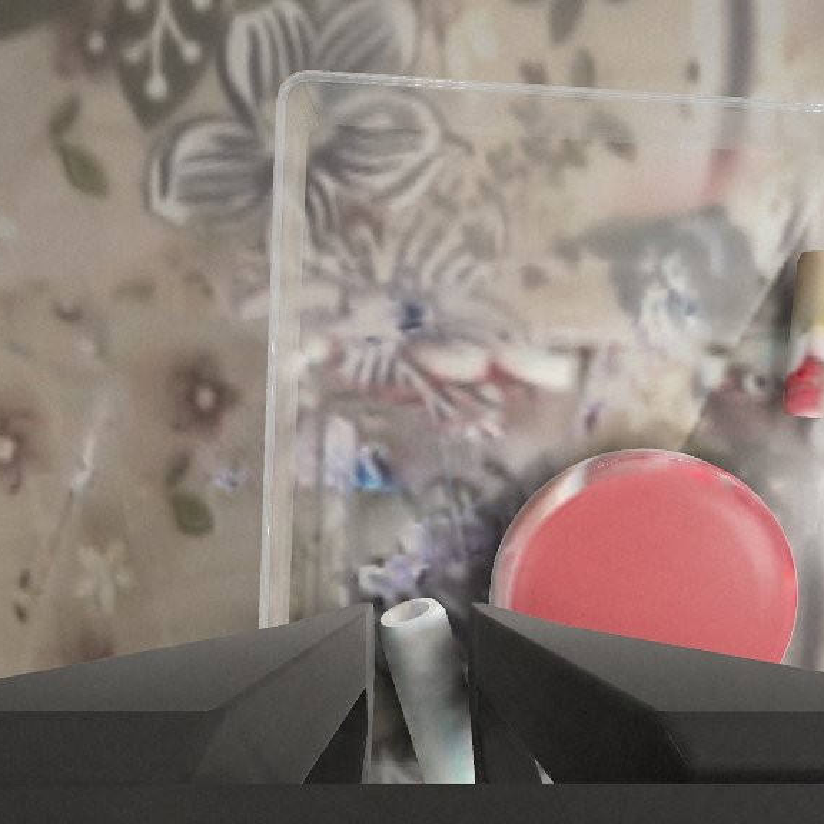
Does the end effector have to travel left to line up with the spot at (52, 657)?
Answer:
Yep
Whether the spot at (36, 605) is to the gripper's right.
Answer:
Nope
